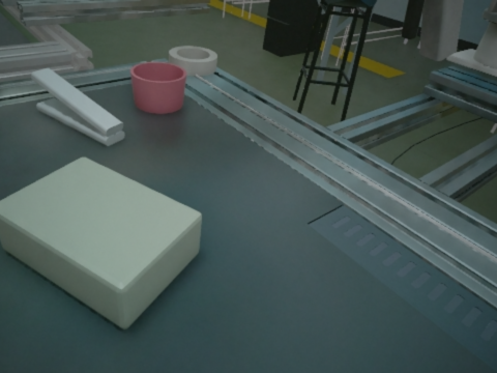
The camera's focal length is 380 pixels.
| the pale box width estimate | 10.4 cm |
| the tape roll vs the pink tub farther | the tape roll |
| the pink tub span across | 5.3 cm |
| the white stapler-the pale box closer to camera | the pale box |
